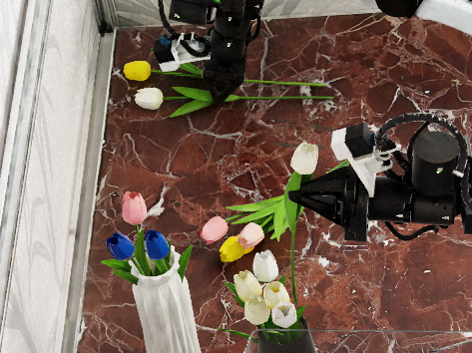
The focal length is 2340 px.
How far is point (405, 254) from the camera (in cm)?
353.6
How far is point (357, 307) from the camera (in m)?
3.482
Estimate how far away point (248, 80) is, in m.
3.852
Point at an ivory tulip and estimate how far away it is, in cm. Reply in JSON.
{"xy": [145, 97], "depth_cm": 383.7}
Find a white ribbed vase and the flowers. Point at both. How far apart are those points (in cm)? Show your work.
White ribbed vase: pixel (157, 302), depth: about 330.6 cm
Flowers: pixel (218, 229), depth: about 356.9 cm
Difference in the image plane: about 14.8 cm
Depth difference = 356.9 - 330.6 = 26.3 cm
Distance = sqrt(difference in the image plane^2 + depth difference^2) = sqrt(14.8^2 + 26.3^2) = 30.2 cm
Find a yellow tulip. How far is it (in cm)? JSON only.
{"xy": [133, 68], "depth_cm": 388.9}
